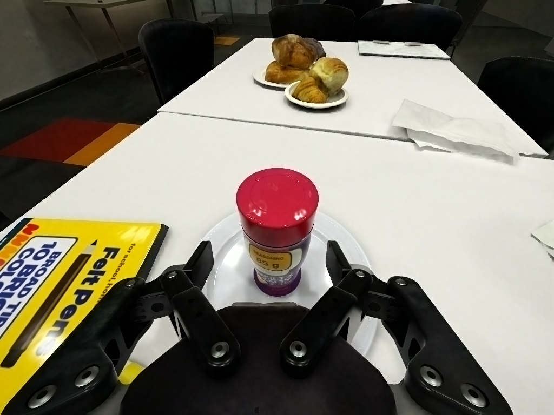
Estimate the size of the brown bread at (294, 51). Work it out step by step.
True span ~ 11.4 cm
Edges: (272, 51), (315, 51)
Span in pixels = 315 - 272 = 43 px
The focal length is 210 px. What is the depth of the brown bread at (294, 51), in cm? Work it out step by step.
Distance = focal length * true span / span in pixels = 210 * 11.4 / 43 = 55.7 cm
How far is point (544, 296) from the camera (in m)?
0.201
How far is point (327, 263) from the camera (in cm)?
15.3
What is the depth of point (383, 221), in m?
0.260
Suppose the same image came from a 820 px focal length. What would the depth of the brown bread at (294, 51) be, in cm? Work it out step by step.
Distance = focal length * true span / span in pixels = 820 * 11.4 / 43 = 217.4 cm
